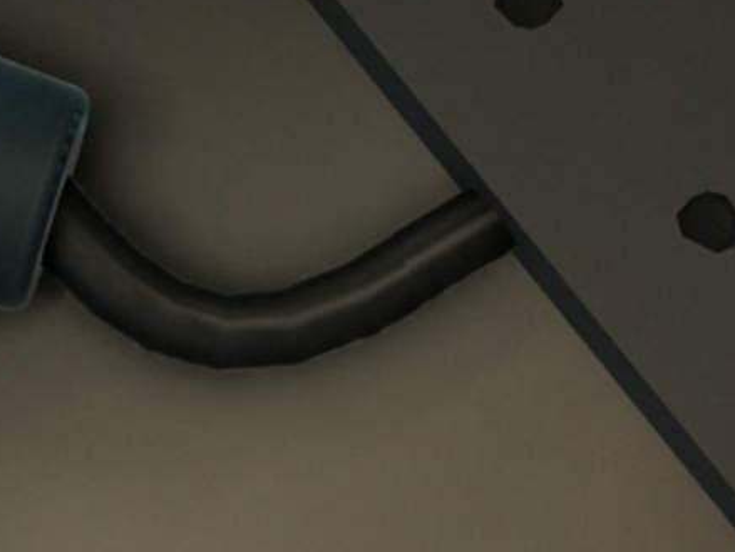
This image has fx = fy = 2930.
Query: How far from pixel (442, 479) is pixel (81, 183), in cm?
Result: 4.2 centimeters
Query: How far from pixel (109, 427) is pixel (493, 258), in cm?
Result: 3.7 centimeters
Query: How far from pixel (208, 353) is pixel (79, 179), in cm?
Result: 2.3 centimeters
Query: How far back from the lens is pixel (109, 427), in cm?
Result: 26.2 centimeters
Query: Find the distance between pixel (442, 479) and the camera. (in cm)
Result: 26.3 centimeters
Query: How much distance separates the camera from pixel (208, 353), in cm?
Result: 25.4 centimeters
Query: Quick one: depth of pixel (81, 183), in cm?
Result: 26.5 centimeters
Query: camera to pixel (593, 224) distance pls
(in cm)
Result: 25.4 centimeters
